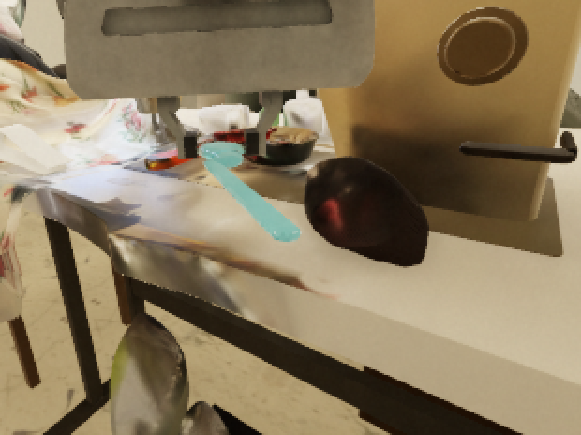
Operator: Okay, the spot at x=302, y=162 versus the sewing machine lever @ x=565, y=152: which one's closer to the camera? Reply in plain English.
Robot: Of the two, the spot at x=302, y=162 and the sewing machine lever @ x=565, y=152, the one nearest the camera is the sewing machine lever @ x=565, y=152.
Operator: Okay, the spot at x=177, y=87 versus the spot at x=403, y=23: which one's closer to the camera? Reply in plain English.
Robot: Of the two, the spot at x=177, y=87 and the spot at x=403, y=23, the one nearest the camera is the spot at x=177, y=87.
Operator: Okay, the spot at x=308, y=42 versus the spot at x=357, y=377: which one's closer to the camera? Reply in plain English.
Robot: Of the two, the spot at x=308, y=42 and the spot at x=357, y=377, the one nearest the camera is the spot at x=308, y=42.
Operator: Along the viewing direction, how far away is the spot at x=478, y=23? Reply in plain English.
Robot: From the viewpoint of this photo, the spot at x=478, y=23 is 10.5 inches away.
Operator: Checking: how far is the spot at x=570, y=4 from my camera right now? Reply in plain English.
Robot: The camera sees the spot at x=570, y=4 at a depth of 10.5 inches.
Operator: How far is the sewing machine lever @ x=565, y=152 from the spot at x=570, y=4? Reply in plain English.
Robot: From the sewing machine lever @ x=565, y=152 to the spot at x=570, y=4 it is 3.6 inches.
